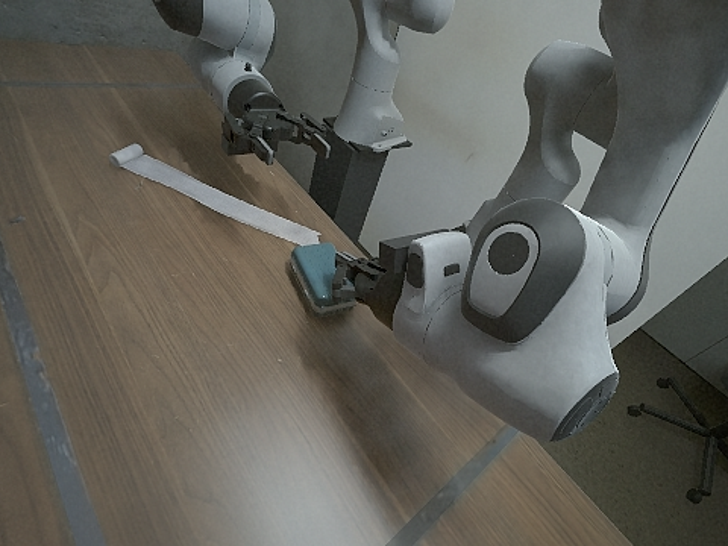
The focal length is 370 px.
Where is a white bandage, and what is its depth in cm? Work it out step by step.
Position in the image: (231, 207)
Endpoints: (118, 151), (318, 241)
Span in the image = √((318 - 118)² + (241 - 151)²) = 219 px
Actual span ≈ 38.0 cm
Depth = focal length × actual span / span in the image = 370 × 38.0 / 219 = 64.2 cm
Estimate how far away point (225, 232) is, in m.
0.613
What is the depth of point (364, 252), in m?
2.036
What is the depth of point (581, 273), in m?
0.250
